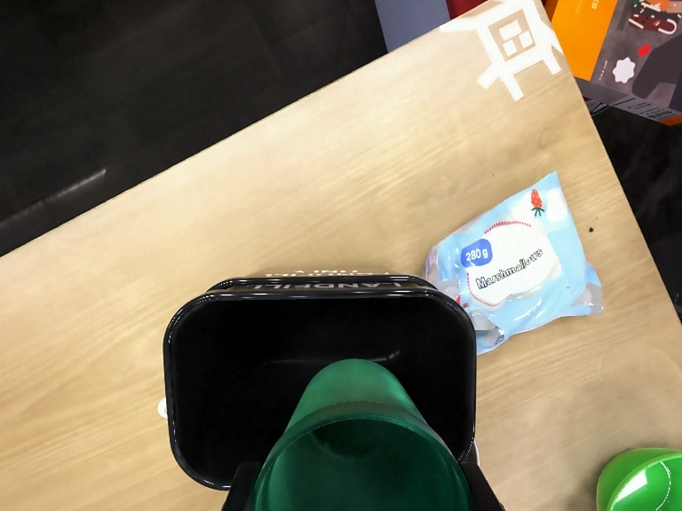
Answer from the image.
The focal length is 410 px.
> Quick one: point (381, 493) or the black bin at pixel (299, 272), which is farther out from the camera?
In this photo, of the black bin at pixel (299, 272) and point (381, 493), the more distant one is the black bin at pixel (299, 272).
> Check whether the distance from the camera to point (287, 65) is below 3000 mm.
yes
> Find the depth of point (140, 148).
The estimated depth of point (140, 148) from the camera is 1172 mm.
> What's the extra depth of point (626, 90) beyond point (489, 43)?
The additional distance from the camera to point (626, 90), beyond point (489, 43), is 145 mm.
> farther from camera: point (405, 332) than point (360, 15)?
no
